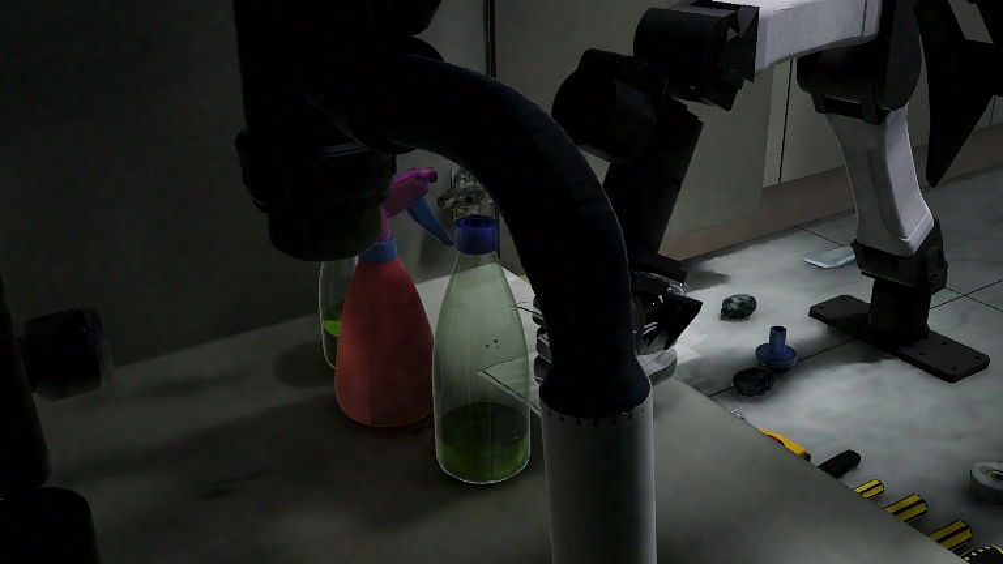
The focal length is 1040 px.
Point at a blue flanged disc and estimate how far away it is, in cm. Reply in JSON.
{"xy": [771, 358], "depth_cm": 111.4}
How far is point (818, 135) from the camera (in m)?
1.38
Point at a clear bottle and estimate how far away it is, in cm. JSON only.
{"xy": [486, 407], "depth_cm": 72.6}
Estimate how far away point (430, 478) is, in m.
0.77
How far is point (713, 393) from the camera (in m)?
1.09
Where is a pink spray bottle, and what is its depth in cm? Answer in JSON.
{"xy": [376, 366], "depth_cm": 79.7}
